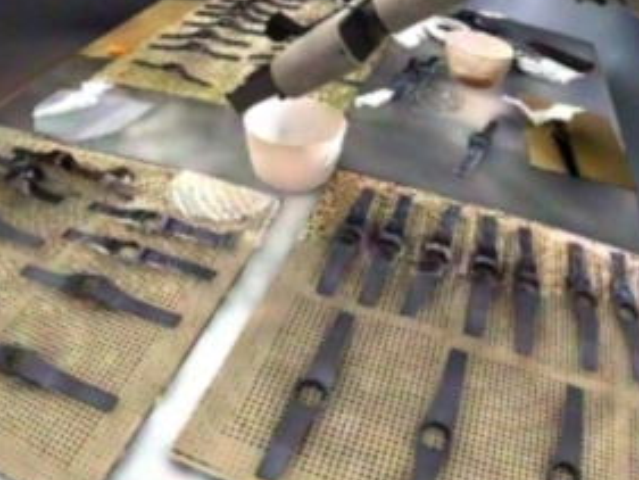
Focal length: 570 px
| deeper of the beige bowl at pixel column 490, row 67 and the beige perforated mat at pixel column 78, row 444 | The beige bowl |
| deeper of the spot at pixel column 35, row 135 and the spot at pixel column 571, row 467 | The spot at pixel column 35, row 135 |
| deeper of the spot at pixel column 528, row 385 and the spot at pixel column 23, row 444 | The spot at pixel column 528, row 385 |
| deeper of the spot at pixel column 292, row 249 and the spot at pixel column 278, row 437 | The spot at pixel column 292, row 249 |
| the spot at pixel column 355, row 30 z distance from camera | 50.7 cm |
